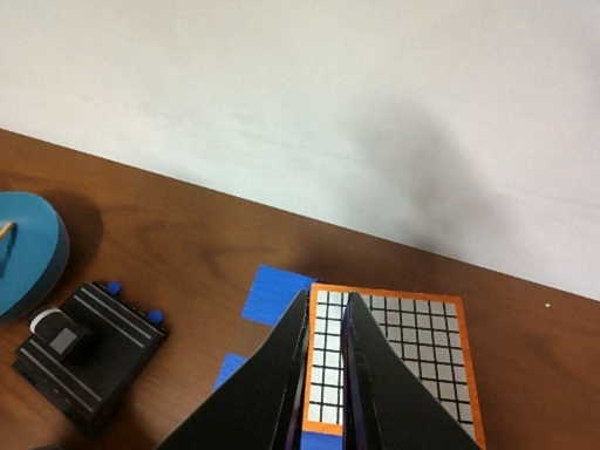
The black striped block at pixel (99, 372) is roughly 0.134 m across.
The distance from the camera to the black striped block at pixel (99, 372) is 0.316 m.
